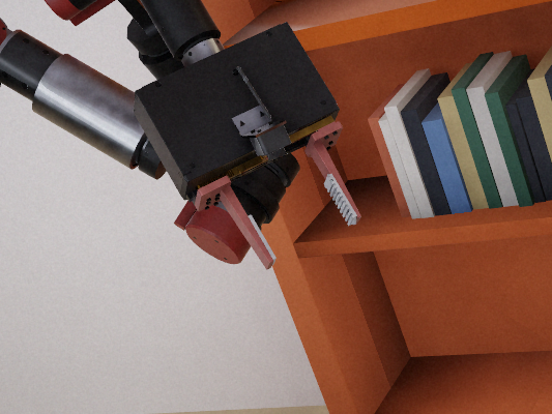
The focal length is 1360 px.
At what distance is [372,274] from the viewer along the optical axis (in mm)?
2776

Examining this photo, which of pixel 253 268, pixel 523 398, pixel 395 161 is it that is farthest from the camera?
pixel 253 268

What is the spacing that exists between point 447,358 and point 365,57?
2.214 ft

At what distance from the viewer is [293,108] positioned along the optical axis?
108.1 cm

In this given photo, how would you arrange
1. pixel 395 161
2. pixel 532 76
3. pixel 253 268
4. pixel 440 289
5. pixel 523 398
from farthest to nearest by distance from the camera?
pixel 253 268 > pixel 440 289 > pixel 523 398 > pixel 395 161 > pixel 532 76

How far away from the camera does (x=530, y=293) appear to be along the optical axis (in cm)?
266.7

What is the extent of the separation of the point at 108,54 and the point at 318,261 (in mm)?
661

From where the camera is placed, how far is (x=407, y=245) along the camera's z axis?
2.416m

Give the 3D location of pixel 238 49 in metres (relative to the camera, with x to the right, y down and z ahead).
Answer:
(-0.030, -0.127, 1.092)

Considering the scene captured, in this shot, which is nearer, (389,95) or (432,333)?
(389,95)

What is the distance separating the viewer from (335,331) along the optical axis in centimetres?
262.6

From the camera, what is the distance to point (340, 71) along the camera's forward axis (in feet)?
8.584

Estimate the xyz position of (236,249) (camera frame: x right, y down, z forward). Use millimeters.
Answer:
(-37, 40, 1264)

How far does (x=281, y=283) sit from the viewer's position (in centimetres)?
259.0

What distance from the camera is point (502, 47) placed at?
7.997ft

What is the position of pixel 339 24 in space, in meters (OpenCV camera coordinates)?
(0.105, -0.305, 2.262)

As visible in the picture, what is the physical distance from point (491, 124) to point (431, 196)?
18.7 centimetres

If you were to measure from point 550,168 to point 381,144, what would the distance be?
1.000 ft

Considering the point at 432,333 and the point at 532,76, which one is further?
the point at 432,333

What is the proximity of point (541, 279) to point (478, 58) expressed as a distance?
1.635ft

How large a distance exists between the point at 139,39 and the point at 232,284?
1.861 m

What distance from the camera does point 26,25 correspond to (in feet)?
9.576

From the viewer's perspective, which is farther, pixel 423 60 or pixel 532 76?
pixel 423 60
